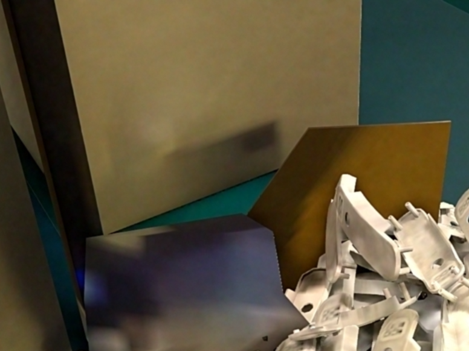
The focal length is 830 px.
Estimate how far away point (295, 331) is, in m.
0.458
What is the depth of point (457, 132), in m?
0.803
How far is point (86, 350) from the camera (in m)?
0.618
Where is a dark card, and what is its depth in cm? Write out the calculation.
Location: (193, 278)
Endpoints: (85, 314), (281, 283)
Apparent size = sqrt((281 - 85)^2 + (314 - 283)^2) = 198 px
Real size ≈ 12.3 cm
Depth = focal length * real size / apparent size = 830 * 12.3 / 198 = 51.6 cm
